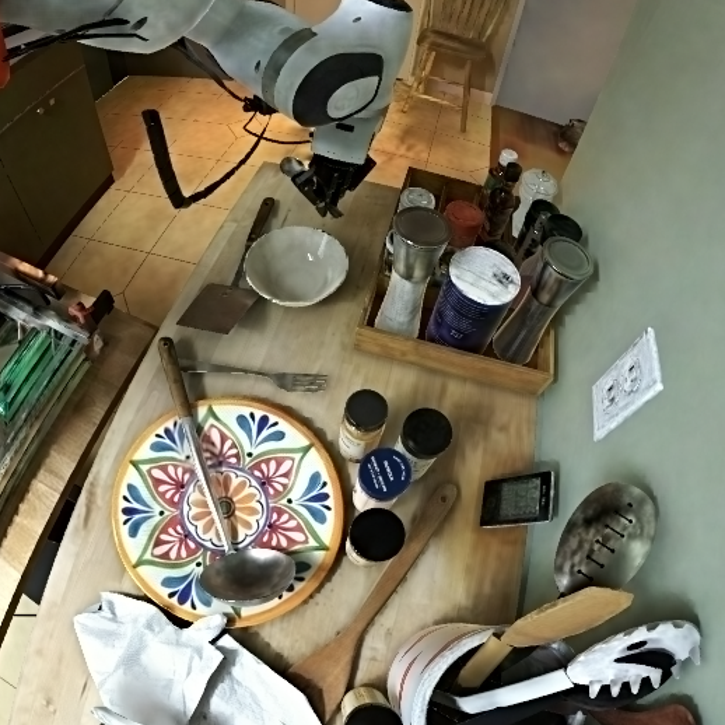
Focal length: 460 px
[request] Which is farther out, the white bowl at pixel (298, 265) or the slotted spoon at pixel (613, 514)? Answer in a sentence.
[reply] The white bowl is the more distant one.
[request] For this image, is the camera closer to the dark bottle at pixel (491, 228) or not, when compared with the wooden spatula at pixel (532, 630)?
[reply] No
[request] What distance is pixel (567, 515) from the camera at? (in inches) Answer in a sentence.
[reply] The camera is 17.0 in from pixel (567, 515).
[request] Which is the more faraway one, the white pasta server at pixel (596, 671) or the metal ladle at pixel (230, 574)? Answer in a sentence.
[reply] I think the metal ladle.
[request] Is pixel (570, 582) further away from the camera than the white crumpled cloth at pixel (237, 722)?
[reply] No
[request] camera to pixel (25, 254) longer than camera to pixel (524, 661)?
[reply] Yes
